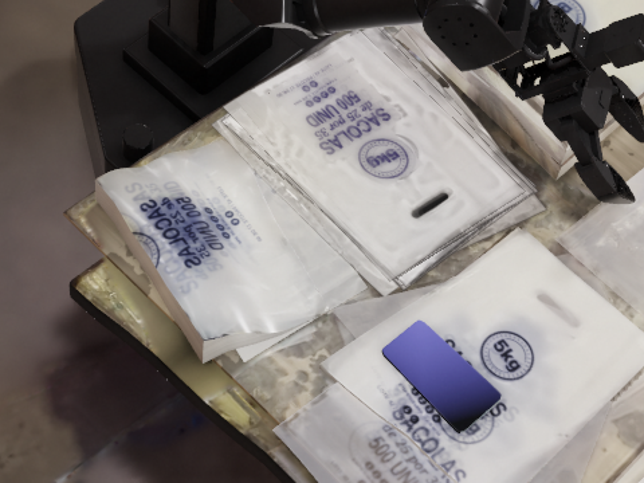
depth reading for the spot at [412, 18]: 5.7 feet
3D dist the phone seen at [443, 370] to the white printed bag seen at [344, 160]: 1.1 feet
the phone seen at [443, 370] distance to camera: 6.7 feet
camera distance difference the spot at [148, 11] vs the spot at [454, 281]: 2.7 feet
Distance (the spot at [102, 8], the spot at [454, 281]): 3.6 feet
